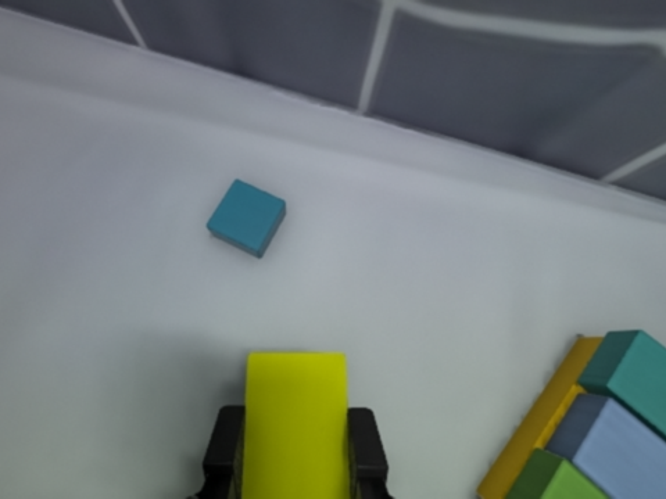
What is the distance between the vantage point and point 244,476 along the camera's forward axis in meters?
0.08

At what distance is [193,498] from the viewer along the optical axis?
6.4 cm

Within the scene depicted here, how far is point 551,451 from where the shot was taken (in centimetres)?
13.3

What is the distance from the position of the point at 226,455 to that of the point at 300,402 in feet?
0.08

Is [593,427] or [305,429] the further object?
[593,427]

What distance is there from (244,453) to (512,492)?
0.11 m

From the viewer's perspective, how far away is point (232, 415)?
0.08 m

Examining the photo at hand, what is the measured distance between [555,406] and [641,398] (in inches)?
1.09

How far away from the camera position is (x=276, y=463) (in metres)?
0.09

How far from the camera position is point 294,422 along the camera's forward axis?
0.09 meters

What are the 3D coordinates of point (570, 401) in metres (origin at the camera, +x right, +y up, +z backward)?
(0.098, -0.064, -0.144)

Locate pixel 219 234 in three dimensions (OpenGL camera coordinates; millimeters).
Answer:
(-59, 7, -149)

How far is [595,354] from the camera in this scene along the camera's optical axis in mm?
150

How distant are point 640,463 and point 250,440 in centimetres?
14.2

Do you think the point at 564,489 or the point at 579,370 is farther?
the point at 579,370

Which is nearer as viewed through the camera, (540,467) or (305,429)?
(305,429)

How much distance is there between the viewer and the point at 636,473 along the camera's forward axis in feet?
0.41
